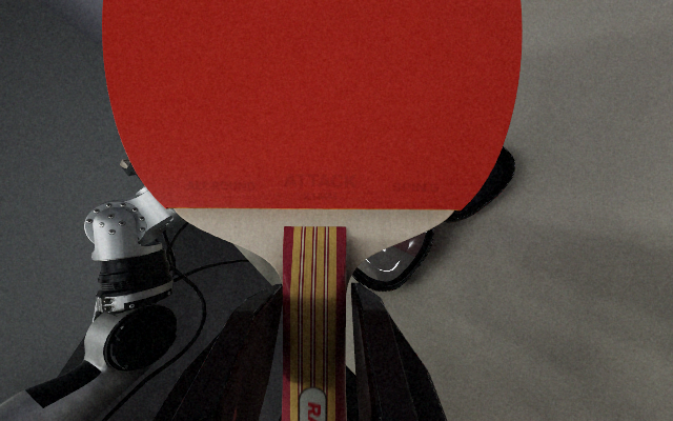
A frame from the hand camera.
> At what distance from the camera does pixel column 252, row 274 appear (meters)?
1.621 m
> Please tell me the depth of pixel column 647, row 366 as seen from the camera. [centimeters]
13.3 cm
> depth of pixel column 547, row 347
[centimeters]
15.9 cm
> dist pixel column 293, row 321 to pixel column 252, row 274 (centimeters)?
172.1 cm
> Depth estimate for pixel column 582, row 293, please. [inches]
6.3 in
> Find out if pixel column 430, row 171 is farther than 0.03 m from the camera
yep
